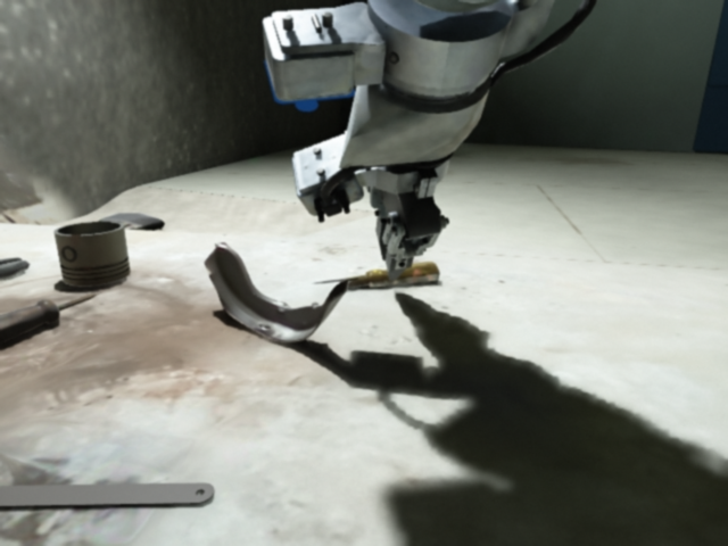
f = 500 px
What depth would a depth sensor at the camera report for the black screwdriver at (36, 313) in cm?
Around 38.5 centimeters.
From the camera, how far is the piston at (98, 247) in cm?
Around 47.5 centimeters.
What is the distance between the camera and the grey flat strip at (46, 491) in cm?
Around 22.7 centimeters.
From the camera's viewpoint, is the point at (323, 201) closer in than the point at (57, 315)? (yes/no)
Yes.
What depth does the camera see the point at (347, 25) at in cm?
Around 25.6 centimeters.
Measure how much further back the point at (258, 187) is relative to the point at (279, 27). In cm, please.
Around 81.7 centimeters.
